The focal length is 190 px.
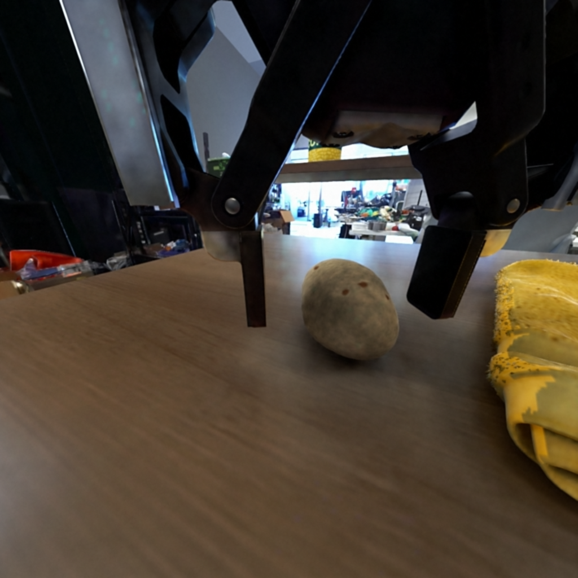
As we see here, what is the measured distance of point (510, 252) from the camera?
289 millimetres

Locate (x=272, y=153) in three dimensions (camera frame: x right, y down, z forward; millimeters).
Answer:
(-4, -35, 49)

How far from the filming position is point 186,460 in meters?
0.053

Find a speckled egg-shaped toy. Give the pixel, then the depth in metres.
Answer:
(366, 323), 0.069 metres

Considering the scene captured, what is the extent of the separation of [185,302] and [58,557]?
0.113 m

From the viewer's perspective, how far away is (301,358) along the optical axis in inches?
3.50

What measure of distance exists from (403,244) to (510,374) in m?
0.321

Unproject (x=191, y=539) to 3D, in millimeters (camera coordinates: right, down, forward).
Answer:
(-21, 54, 41)

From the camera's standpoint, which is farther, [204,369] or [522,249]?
[522,249]

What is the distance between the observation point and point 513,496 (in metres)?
0.047

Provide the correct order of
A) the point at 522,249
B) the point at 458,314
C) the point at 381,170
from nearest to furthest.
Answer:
the point at 458,314 < the point at 381,170 < the point at 522,249

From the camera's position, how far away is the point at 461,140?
0.186 ft

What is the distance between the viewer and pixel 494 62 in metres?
0.042

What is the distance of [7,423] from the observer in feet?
0.204

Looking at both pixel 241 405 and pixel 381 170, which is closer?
pixel 241 405

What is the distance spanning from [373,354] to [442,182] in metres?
0.069

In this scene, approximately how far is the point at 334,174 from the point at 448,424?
0.371 meters

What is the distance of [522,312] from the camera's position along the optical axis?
0.290 feet
